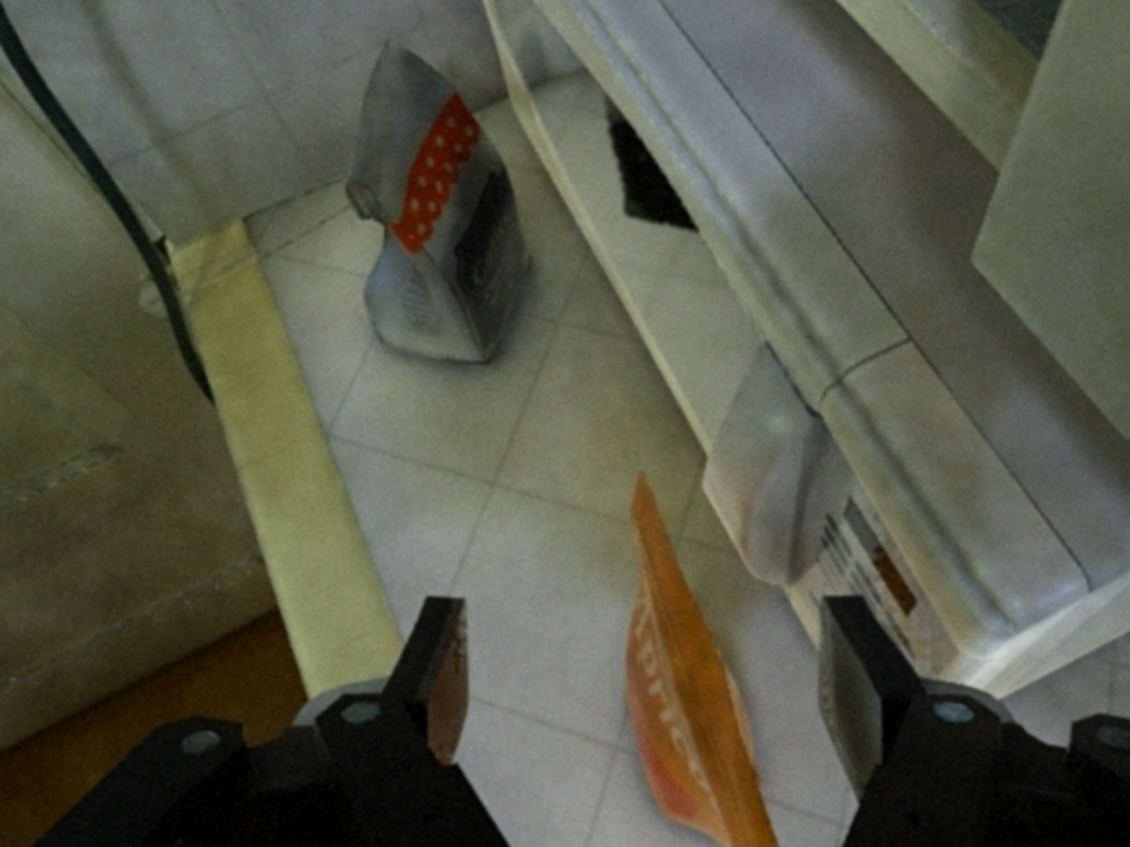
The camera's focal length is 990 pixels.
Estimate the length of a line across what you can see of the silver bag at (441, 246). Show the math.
Physical size ≈ 18.1 cm
Edge pixels: (409, 51), (461, 362)
Size in pixels = sqrt((461 - 409)^2 + (362 - 51)^2) = 315 px
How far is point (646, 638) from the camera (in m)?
0.398
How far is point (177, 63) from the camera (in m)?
0.563
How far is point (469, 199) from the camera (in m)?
0.524
